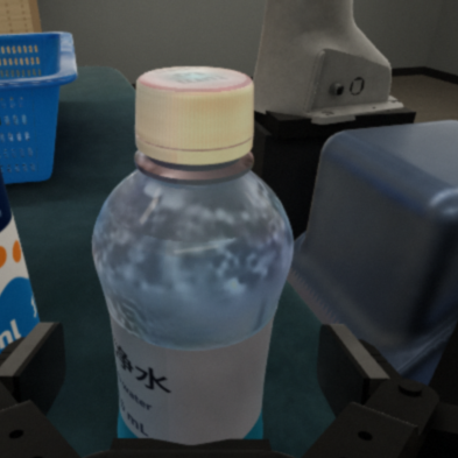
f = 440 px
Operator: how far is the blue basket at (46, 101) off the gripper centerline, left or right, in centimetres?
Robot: left: 13.3 cm
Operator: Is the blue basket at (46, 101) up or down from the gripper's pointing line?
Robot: up
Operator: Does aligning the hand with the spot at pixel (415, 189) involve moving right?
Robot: yes
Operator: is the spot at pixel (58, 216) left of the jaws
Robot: yes
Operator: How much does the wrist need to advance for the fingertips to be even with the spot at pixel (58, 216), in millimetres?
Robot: 245 mm
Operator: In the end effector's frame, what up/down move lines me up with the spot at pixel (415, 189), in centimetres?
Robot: up: 2.8 cm
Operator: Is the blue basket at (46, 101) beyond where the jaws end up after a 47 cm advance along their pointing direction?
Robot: no
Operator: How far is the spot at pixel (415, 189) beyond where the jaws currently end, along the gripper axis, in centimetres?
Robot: 25.9 cm
